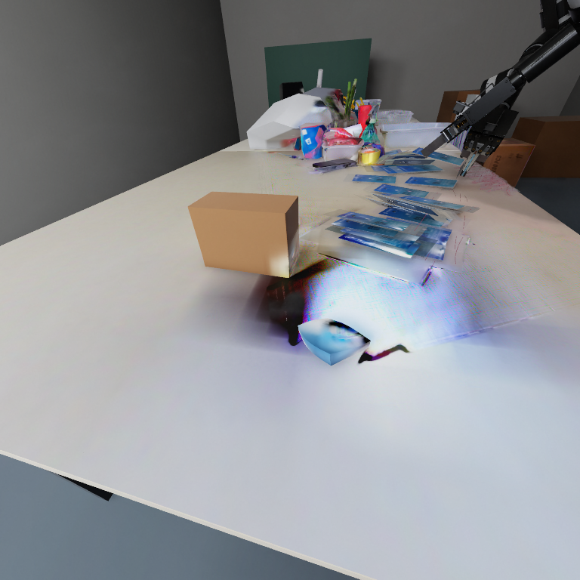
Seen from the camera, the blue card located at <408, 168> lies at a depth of 91 centimetres.
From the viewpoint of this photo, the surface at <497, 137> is 72 centimetres away.
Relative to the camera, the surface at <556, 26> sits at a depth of 85 centimetres.
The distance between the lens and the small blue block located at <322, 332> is 29 centimetres.
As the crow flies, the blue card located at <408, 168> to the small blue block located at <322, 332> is 88 centimetres.
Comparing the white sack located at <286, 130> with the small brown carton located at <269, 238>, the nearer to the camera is the small brown carton.
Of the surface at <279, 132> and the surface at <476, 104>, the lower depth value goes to the surface at <476, 104>.
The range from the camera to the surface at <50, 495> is 81 centimetres.
